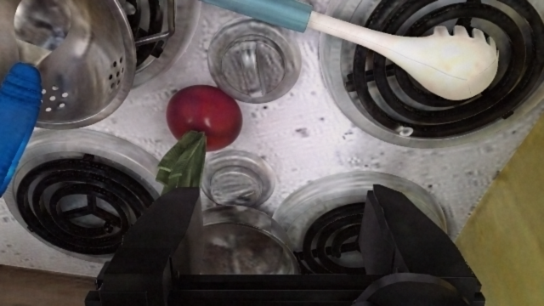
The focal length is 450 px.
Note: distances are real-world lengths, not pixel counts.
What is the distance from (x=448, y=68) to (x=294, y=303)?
15.3 centimetres

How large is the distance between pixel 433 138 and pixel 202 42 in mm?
150

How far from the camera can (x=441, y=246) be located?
4.57 inches

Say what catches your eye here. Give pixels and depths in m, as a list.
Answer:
- white pasta spoon [434,70]: 0.219 m
- radish [204,116]: 0.265 m
- stove knob [256,59]: 0.240 m

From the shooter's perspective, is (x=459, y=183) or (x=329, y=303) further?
(x=459, y=183)

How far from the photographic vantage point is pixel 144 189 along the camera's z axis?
0.313 m

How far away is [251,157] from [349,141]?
67 mm

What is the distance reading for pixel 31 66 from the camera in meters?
0.216

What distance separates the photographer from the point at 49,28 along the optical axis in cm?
21.8

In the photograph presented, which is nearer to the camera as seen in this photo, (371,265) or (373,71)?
(371,265)

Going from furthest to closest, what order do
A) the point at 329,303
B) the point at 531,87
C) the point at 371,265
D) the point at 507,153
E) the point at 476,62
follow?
the point at 507,153 → the point at 531,87 → the point at 476,62 → the point at 371,265 → the point at 329,303

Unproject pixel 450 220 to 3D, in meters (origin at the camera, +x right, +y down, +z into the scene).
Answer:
(0.134, 0.051, 0.337)

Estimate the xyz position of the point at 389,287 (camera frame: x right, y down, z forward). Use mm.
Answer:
(26, 29, 98)

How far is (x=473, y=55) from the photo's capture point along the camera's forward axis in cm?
21.5

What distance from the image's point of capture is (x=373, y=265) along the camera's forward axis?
13.4cm

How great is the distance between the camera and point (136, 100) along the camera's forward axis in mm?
283

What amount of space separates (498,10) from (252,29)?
0.124 metres

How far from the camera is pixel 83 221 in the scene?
1.144 feet
